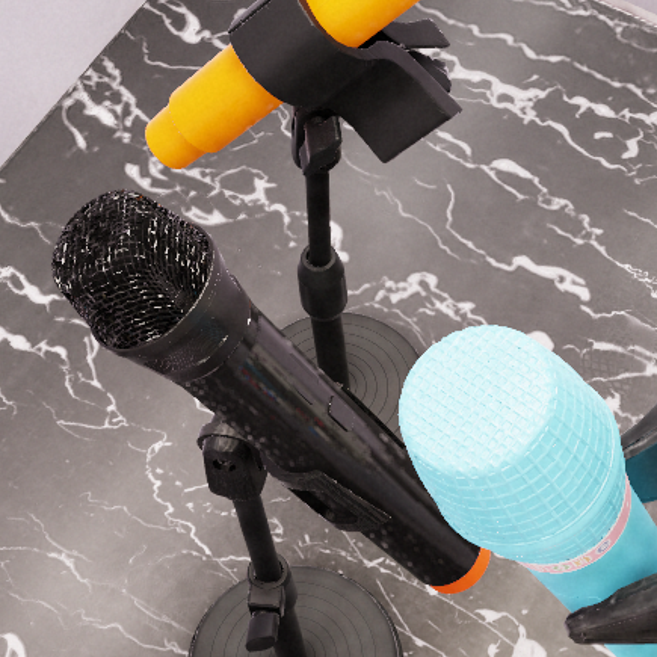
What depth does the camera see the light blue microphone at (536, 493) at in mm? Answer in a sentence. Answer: The camera sees the light blue microphone at (536, 493) at a depth of 332 mm.
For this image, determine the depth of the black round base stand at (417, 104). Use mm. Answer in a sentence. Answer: The camera is separated from the black round base stand at (417, 104) by 655 mm.
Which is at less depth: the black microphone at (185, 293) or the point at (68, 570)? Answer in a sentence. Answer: Out of the black microphone at (185, 293) and the point at (68, 570), closest to the camera is the black microphone at (185, 293).
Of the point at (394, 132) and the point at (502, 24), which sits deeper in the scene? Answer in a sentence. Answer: From the camera's viewpoint, the farther of the point at (394, 132) and the point at (502, 24) is the point at (502, 24).
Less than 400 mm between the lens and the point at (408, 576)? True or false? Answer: False.
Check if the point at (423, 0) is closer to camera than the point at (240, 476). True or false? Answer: False.
